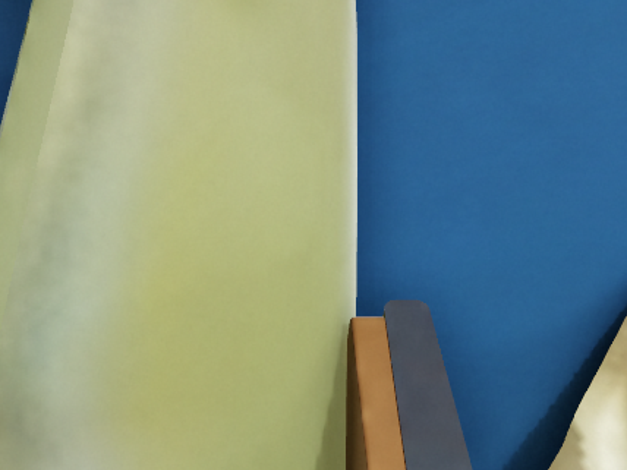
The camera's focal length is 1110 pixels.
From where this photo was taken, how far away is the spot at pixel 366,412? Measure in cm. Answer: About 9.2 centimetres from the camera.
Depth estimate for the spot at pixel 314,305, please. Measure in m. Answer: I'd say 0.096 metres.
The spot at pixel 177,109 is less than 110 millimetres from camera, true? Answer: yes
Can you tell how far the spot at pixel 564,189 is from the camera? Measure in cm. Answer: I'd say 12.5 centimetres.
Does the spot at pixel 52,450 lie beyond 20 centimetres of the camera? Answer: no
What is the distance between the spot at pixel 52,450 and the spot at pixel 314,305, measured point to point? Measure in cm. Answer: I get 2.5 centimetres.
